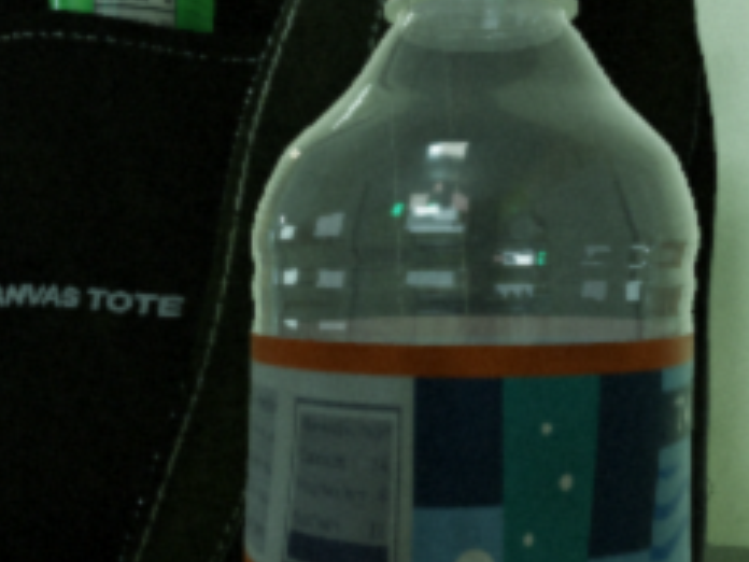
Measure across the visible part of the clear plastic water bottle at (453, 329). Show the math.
True span ≈ 5.8 cm
Edge pixels: (255, 327), (693, 333)
Span in pixels = √((693 - 255)² + (333 - 327)²) = 438 px
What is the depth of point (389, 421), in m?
0.109
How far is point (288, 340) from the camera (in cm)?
11.8
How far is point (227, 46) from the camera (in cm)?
33.2
